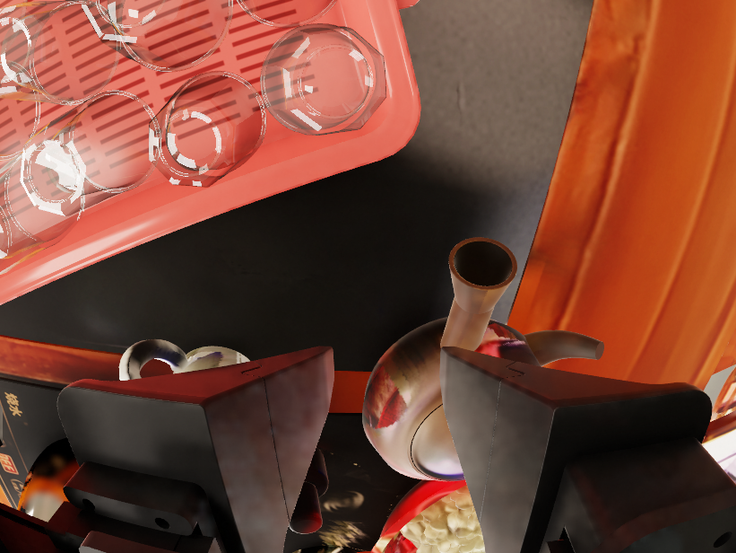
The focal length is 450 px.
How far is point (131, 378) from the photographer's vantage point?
176mm

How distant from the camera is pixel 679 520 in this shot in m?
0.036

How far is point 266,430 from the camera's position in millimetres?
76

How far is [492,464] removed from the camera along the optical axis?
0.077 meters

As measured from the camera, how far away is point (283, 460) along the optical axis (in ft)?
0.276

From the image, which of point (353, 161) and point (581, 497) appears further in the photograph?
point (353, 161)

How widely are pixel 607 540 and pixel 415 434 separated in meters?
0.206

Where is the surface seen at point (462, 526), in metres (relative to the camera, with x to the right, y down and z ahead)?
(0.072, 0.201, 0.315)

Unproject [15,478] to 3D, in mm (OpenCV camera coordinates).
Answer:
(-298, 172, 269)

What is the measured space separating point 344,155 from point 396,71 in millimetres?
39

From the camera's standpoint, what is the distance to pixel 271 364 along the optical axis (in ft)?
0.294

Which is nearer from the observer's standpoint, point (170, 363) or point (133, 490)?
point (133, 490)

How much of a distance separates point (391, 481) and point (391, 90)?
296 mm

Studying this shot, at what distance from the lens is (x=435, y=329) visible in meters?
0.245

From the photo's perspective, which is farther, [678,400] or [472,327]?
[472,327]

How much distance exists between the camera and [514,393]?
0.219 ft

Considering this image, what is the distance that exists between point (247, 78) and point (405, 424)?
189 millimetres

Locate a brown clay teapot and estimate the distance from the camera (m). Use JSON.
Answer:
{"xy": [489, 266], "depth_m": 0.192}
